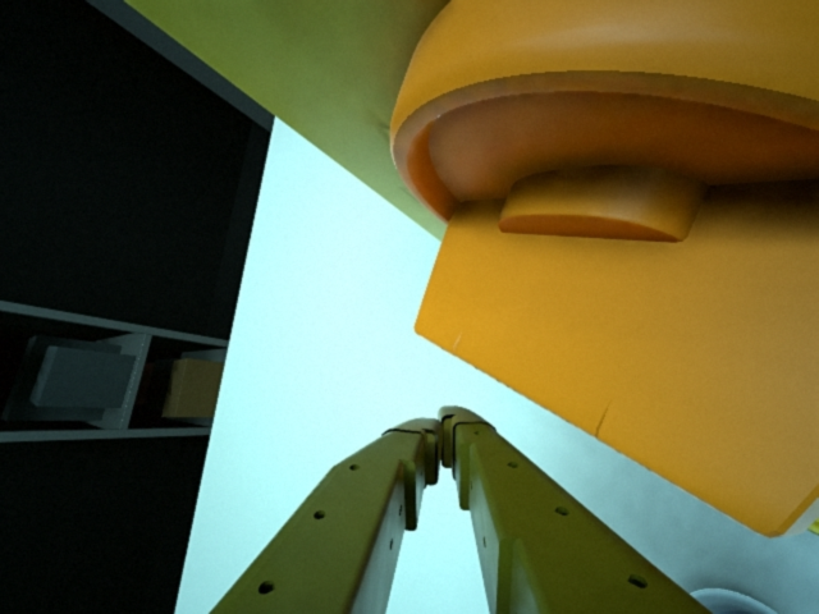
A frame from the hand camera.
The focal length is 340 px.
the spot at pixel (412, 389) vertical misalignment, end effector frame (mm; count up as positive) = -96
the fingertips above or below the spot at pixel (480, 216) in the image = below
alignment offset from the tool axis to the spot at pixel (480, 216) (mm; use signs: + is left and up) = (-24, 46)
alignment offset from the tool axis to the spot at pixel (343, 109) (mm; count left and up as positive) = (10, 71)
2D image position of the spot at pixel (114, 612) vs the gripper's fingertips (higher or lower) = lower
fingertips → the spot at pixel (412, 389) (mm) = 219
